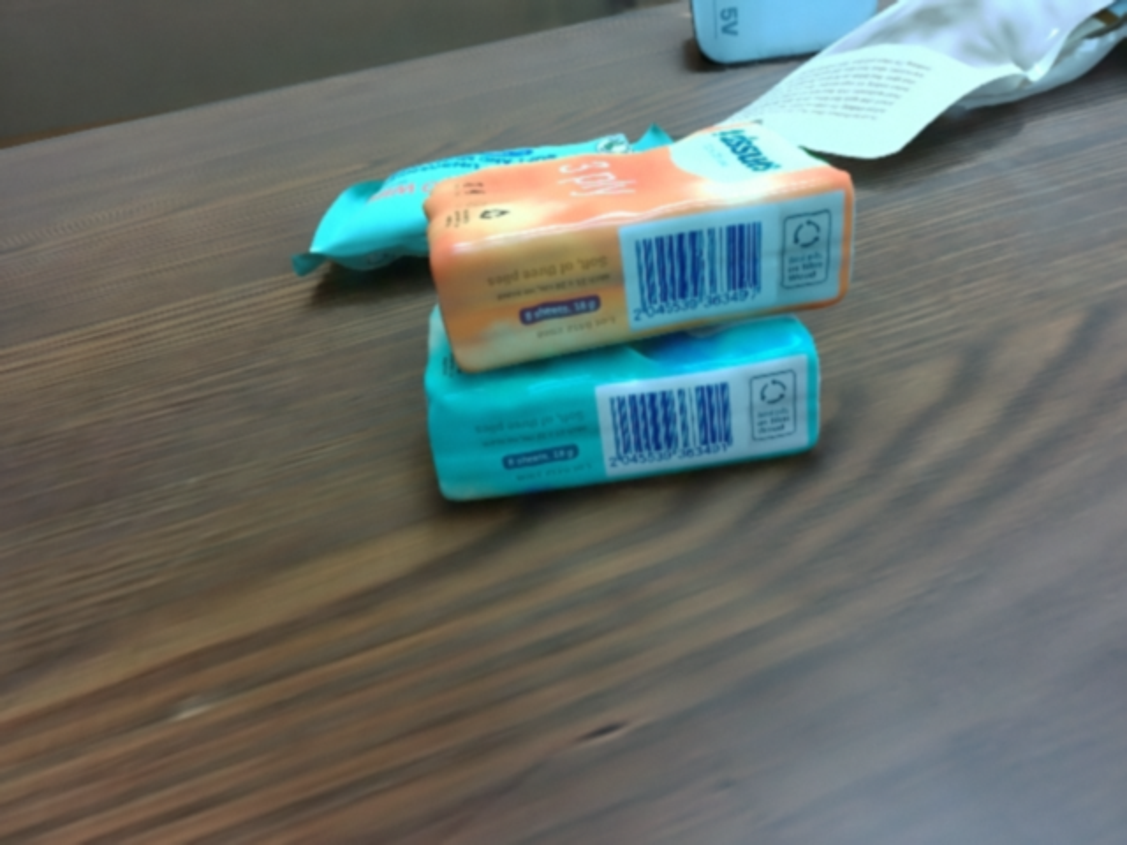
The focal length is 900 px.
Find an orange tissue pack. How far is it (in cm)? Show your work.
Pixel: (511, 273)
Edge pixels: (433, 279), (854, 200)
Apparent size = sqrt((854 - 433)**2 + (279 - 200)**2) = 428 px
Actual size ~ 7.1 cm
Depth = focal length * actual size / apparent size = 900 * 7.1 / 428 = 14.9 cm
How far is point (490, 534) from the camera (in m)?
0.17
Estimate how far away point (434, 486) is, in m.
0.18
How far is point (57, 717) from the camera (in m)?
0.14
